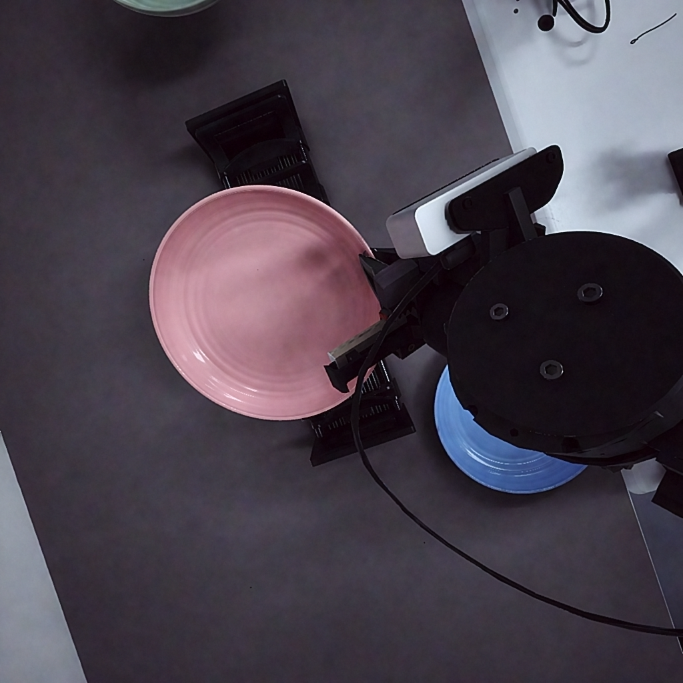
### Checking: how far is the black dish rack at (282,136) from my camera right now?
About 0.452 meters from the camera.

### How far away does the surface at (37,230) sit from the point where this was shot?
That's 0.490 meters.

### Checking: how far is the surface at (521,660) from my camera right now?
0.459 meters from the camera.

